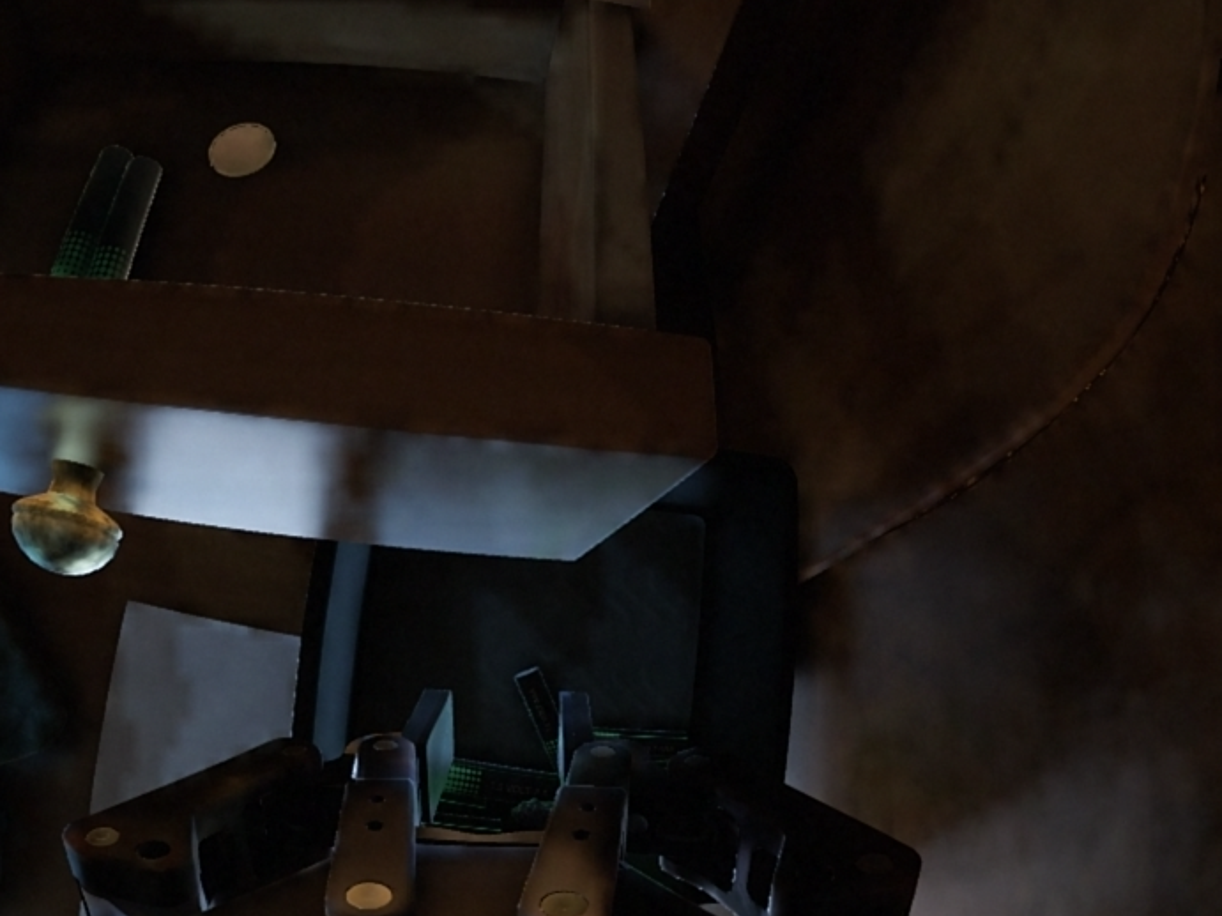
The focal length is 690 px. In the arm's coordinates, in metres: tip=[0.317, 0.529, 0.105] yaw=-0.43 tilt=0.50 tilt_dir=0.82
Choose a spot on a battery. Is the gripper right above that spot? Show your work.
Battery: at (529, 683)
Going straight down, the gripper lands at: (478, 735)
Error right in the image ~ 0.018 m
Error up in the image ~ 0.020 m
Image right, in the arm's axes = (cos(yaw), sin(yaw)) = (cos(-0.43), sin(-0.43)) = (0.909, -0.417)
Image up, in the arm's axes = (-sin(yaw), cos(yaw)) = (0.417, 0.909)
Move = error right * image right + error up * image up = 0.018 * (0.909, -0.417) + 0.020 * (0.417, 0.909) = (0.025, 0.011) m
Target = tip + move = (0.317, 0.529) + (0.025, 0.011) = (0.342, 0.540) m
Length of the move = sqrt(0.025**2 + 0.011**2) = 0.027 m
Lined up (within 0.02 m)? 0.027 >= 0.02, so no
